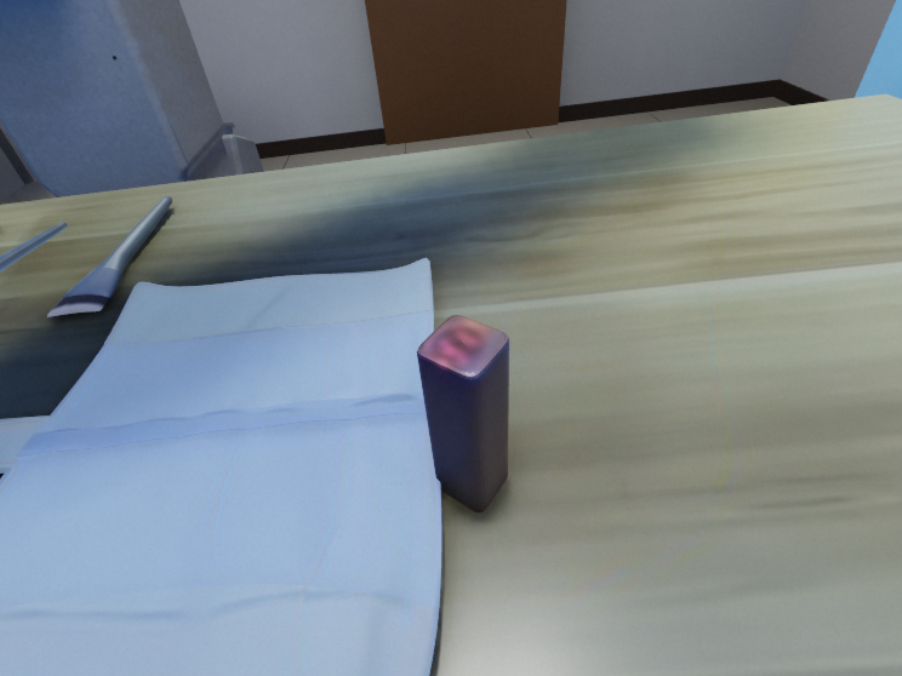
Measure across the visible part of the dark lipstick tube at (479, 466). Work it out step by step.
Real size ≈ 2.7 cm
Edge pixels: (435, 474), (507, 462)
Apparent size = √((507 − 435)² + (474 − 462)²) = 73 px
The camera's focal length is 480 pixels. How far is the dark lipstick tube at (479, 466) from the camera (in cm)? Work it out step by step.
Distance = focal length × real size / apparent size = 480 × 2.7 / 73 = 17.8 cm
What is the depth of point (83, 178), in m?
0.572
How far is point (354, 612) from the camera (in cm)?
14.7
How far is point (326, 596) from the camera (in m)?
0.152
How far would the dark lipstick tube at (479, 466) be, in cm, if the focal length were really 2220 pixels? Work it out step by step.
Distance = focal length × real size / apparent size = 2220 × 2.7 / 73 = 82.1 cm
